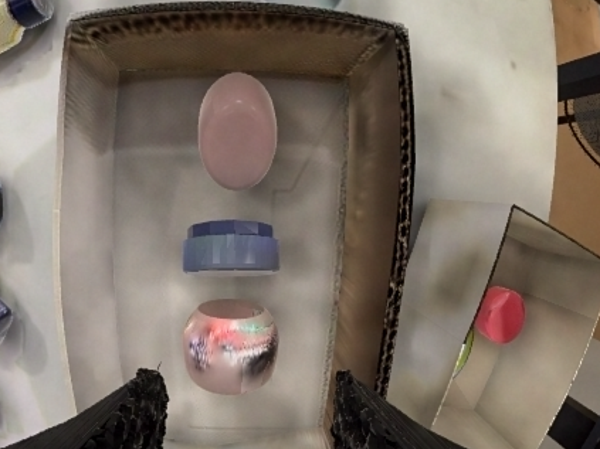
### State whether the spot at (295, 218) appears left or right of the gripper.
Confirmed: right.

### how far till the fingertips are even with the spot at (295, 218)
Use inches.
The spot at (295, 218) is 3.2 inches ahead.

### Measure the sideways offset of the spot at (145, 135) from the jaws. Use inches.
Approximately 1.9 inches left.

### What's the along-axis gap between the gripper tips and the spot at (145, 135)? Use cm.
Close to 8.6 centimeters.

